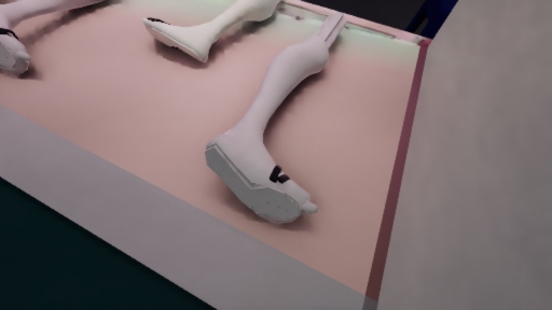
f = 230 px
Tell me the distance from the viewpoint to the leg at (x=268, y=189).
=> About 132 mm.
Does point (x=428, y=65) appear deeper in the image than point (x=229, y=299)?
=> Yes.
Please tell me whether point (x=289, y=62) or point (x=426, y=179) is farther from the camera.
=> Point (x=289, y=62).
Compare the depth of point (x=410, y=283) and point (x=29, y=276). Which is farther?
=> Point (x=29, y=276).
